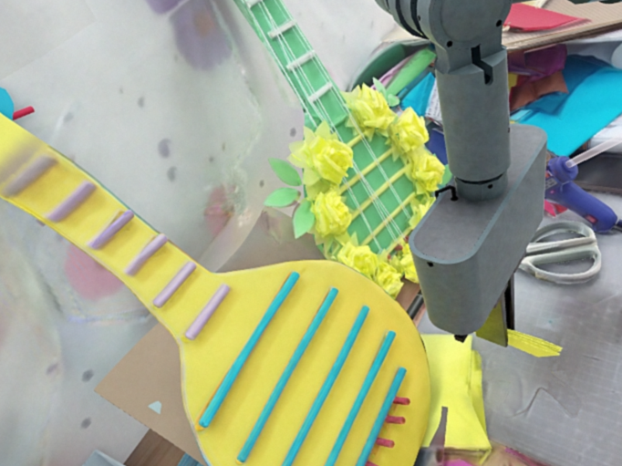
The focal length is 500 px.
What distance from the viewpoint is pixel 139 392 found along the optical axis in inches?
18.80

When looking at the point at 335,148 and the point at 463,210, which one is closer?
the point at 463,210

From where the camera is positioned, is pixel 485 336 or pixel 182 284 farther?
pixel 485 336

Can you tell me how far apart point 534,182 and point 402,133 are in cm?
26.1

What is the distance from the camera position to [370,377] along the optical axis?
0.454 meters

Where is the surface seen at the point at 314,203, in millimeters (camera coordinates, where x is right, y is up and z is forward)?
(4, 32, 551)

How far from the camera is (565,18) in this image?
74.4 centimetres

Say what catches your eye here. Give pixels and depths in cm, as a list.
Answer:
- yellow toy guitar [262, 399]: 40.4 cm
- purple glue gun [564, 185]: 58.6 cm

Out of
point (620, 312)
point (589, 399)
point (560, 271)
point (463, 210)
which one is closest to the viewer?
point (463, 210)

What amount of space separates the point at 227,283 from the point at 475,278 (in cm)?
19.9

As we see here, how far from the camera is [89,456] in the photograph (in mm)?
521

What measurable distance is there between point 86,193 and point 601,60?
2.393 ft

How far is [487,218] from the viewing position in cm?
33.8

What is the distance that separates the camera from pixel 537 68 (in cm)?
69.3

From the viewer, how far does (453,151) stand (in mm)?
332

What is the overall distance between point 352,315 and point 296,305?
0.192ft

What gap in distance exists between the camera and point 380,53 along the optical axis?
0.818 m

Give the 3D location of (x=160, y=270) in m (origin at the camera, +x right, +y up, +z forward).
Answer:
(-0.119, -0.030, 0.397)
